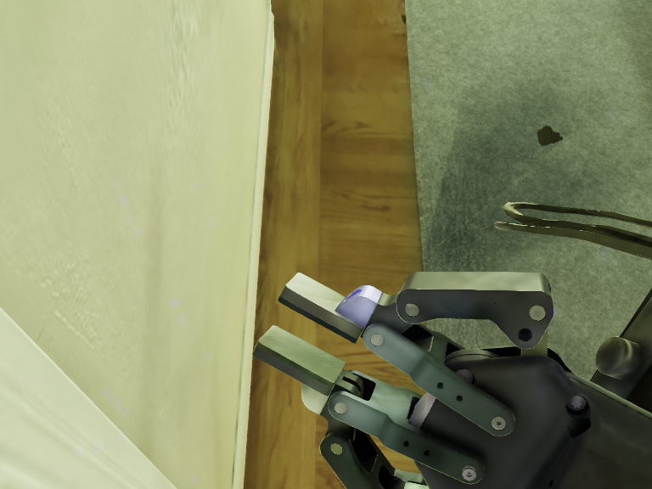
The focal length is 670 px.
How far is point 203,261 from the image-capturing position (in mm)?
770

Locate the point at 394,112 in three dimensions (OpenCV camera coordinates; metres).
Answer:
(0.181, -0.350, 1.777)

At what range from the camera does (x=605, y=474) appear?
0.793 ft

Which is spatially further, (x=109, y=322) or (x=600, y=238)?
(x=109, y=322)

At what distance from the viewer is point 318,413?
0.291 metres

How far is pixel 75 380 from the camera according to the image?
344 mm

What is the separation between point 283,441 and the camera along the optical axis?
1.359m

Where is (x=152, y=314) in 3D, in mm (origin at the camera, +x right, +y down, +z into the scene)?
(-134, 54, 516)

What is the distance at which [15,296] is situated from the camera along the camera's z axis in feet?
0.882

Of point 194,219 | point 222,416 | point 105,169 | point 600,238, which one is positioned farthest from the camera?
point 222,416

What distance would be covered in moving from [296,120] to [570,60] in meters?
0.799

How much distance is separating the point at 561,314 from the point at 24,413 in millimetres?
1422

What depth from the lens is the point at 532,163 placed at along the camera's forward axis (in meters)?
1.710

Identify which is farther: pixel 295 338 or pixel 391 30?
pixel 391 30

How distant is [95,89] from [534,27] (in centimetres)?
182.3

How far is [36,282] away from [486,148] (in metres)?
1.556

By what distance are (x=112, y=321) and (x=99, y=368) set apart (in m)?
0.034

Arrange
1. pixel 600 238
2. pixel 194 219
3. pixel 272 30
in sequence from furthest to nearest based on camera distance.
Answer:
1. pixel 272 30
2. pixel 194 219
3. pixel 600 238

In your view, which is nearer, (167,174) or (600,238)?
(600,238)

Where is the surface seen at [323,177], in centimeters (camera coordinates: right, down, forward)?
(-0.7, -16.6, 166.9)

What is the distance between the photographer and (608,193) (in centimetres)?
167.7

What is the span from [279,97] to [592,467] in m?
1.629

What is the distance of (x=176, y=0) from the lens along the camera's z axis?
57.1 centimetres
